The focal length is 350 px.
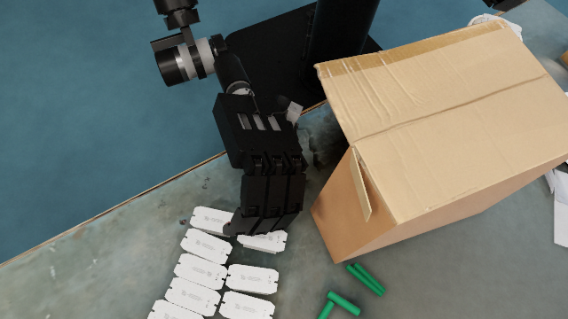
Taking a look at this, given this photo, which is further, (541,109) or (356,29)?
(356,29)

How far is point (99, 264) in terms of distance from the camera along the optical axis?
59.3 cm

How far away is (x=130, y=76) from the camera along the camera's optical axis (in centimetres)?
169.4

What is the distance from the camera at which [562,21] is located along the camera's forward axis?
97.6cm

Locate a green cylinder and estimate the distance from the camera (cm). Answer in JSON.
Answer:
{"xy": [381, 290], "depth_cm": 59.8}

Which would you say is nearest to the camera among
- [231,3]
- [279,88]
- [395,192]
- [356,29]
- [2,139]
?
[395,192]

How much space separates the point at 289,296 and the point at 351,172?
27.1 cm

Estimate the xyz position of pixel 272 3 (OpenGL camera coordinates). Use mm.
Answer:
(-69, 895, -2005)

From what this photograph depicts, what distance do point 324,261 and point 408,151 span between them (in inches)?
11.29

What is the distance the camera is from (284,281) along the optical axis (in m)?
0.603

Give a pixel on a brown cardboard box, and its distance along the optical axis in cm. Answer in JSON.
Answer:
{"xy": [443, 150], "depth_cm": 42.9}

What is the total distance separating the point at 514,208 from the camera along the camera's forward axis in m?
0.699

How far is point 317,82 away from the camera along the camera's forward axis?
1.177 m

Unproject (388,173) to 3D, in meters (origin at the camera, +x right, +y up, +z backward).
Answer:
(0.123, -0.016, -0.412)

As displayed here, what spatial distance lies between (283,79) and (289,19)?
305mm

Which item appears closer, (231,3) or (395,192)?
(395,192)

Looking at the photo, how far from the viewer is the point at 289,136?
549 millimetres

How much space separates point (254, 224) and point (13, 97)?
1643mm

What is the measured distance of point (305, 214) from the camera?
66.1cm
